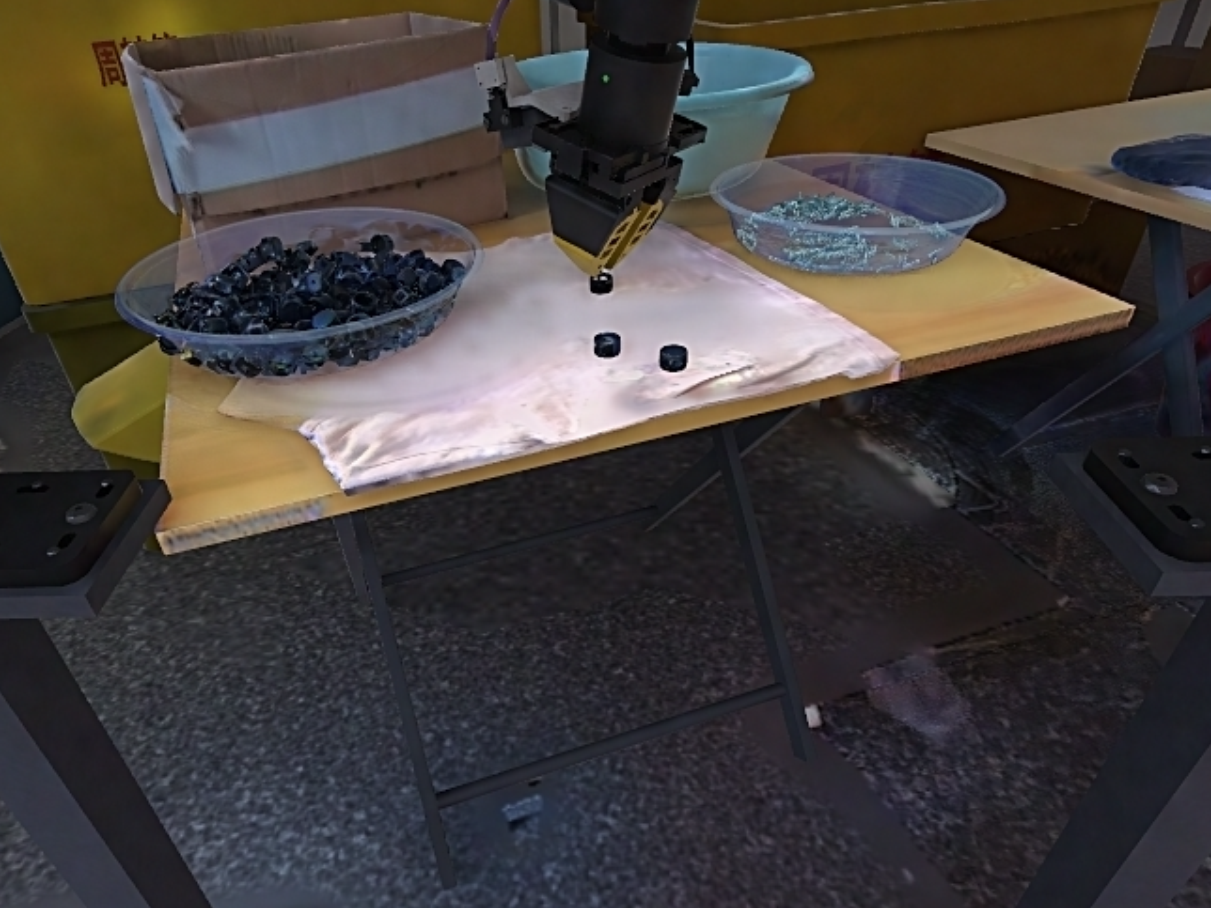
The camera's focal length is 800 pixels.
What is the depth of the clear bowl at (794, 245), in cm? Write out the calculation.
Physical span ≈ 17.8 cm
Edges: (730, 213), (998, 213)
Span in pixels = 998 − 730 = 268 px
Distance = focal length × physical span ÷ span in pixels = 800 × 17.8 ÷ 268 = 53.1 cm
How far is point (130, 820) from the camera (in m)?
0.491
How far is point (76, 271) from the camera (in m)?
0.978
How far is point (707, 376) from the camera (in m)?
0.458
